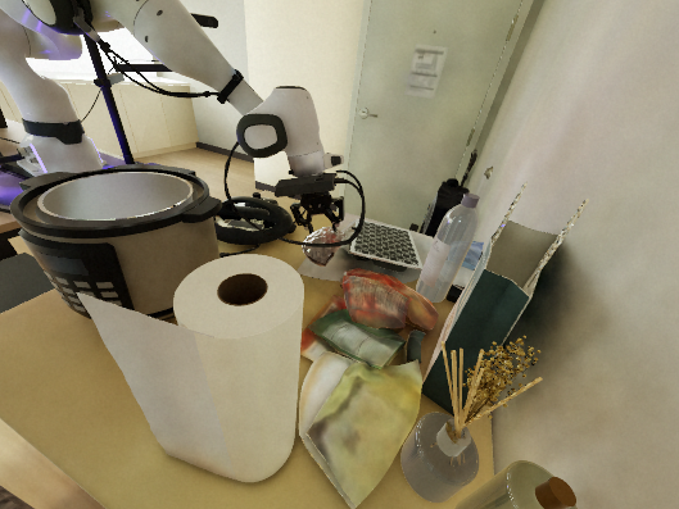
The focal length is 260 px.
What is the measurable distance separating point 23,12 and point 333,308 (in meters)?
0.89

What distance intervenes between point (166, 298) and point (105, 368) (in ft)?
0.46

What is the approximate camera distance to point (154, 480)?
1.072ft

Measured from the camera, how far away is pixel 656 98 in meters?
0.33

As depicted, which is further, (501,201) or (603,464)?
(501,201)

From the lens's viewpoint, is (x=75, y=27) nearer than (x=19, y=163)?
Yes

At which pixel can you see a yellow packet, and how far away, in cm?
(367, 408), 37.5 cm

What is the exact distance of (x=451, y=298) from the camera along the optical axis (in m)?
0.67

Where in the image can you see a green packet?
[361,344]

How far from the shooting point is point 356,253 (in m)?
0.70

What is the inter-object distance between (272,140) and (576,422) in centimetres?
63.5

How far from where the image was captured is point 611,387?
0.827 feet

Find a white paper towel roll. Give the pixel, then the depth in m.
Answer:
(220, 387), 0.217 m

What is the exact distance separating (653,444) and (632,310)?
118 mm

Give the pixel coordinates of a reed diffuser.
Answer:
[425, 466]

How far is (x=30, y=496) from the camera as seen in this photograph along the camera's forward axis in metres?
0.81

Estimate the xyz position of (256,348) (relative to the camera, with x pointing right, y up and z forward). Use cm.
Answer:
(-6.2, -7.1, 19.6)

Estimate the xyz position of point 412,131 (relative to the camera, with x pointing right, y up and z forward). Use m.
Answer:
(0.581, 0.966, 2.072)

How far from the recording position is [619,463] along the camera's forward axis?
0.723ft

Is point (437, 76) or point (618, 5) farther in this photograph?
point (437, 76)

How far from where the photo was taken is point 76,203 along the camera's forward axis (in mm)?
487
